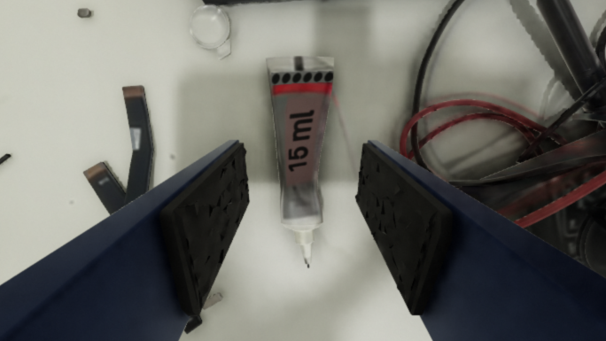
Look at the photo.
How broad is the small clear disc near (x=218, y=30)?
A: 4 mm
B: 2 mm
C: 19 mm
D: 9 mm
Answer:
C
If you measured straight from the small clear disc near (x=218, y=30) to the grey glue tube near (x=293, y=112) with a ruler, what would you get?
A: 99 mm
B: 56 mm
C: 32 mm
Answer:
B
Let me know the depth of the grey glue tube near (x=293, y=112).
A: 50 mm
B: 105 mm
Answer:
B
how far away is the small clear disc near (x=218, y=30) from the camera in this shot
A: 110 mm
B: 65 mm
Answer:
A
